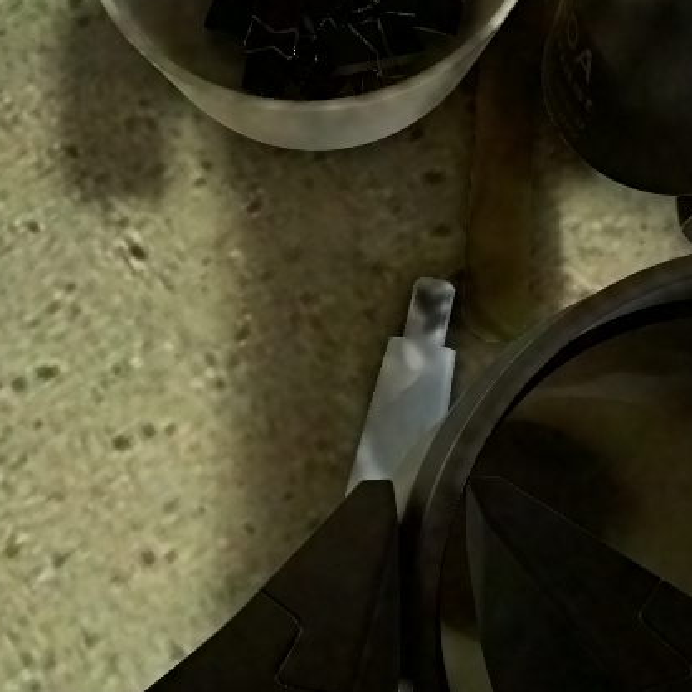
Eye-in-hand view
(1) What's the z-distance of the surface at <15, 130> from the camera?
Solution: approximately 14.3 inches
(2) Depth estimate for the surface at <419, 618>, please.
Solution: approximately 3.2 inches
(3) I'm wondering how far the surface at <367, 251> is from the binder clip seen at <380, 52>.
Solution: approximately 3.0 inches
